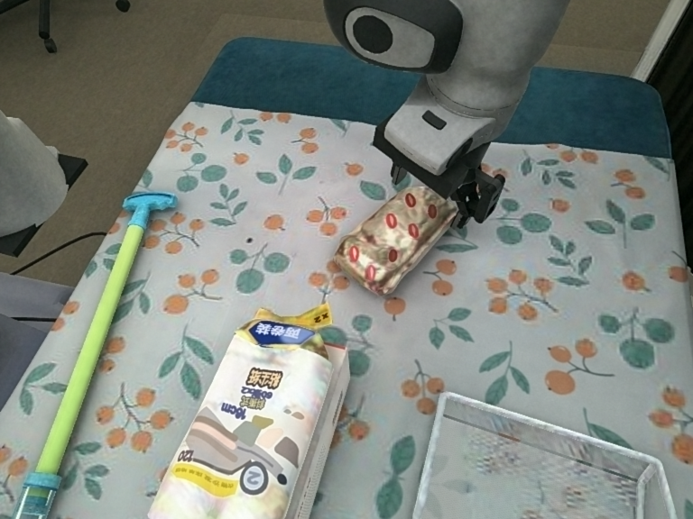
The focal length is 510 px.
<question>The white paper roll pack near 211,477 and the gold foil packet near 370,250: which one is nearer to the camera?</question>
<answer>The white paper roll pack.</answer>
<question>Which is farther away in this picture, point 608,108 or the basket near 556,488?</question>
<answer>Point 608,108, by depth.</answer>
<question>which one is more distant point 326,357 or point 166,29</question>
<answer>I think point 166,29.</answer>
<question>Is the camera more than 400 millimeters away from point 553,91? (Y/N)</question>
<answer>Y</answer>
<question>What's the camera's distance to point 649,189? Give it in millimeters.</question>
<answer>Maybe 664 millimeters.</answer>
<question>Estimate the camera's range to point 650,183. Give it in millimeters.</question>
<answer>670 millimeters or so.</answer>
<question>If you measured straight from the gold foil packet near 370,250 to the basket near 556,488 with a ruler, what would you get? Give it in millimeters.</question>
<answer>Roughly 309 millimeters.</answer>
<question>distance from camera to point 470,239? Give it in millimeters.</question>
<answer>Its depth is about 638 millimeters.</answer>
